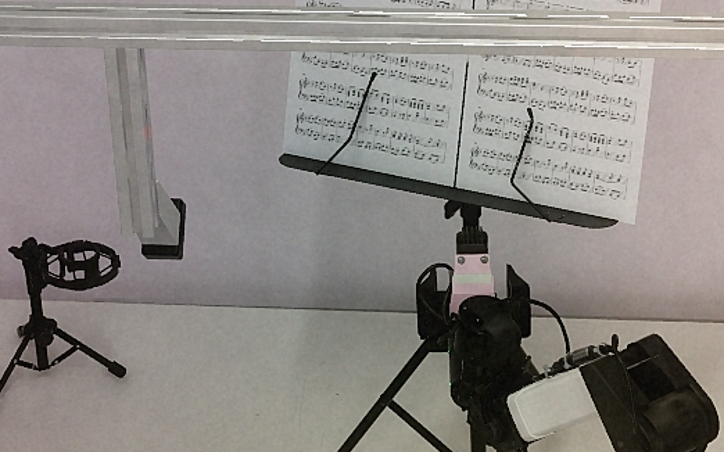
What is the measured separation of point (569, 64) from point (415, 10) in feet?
2.238

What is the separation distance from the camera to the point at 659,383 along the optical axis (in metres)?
3.245

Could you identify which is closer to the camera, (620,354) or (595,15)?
(595,15)

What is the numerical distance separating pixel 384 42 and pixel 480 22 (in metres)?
0.085

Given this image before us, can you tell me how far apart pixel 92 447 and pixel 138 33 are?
3.972ft

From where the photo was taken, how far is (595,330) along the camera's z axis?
412.4cm

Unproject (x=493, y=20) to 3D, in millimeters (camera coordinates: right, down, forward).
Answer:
(112, -176, 2773)

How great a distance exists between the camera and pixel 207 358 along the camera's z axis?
4.110 m

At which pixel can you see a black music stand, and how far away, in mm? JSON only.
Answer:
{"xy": [466, 203], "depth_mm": 3500}

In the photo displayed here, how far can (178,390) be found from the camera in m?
4.048

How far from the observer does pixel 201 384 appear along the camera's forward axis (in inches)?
159.71

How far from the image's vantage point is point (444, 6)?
11.499 ft

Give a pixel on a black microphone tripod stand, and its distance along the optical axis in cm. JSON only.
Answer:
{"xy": [33, 257], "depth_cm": 399.8}

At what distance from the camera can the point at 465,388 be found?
3473 millimetres

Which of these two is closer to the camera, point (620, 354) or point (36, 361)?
point (620, 354)

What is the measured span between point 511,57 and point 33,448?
2.814 feet

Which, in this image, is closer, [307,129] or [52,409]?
[307,129]

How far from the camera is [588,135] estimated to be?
3460 mm

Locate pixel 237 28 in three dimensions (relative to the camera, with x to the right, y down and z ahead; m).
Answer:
(-0.107, -0.171, 2.799)
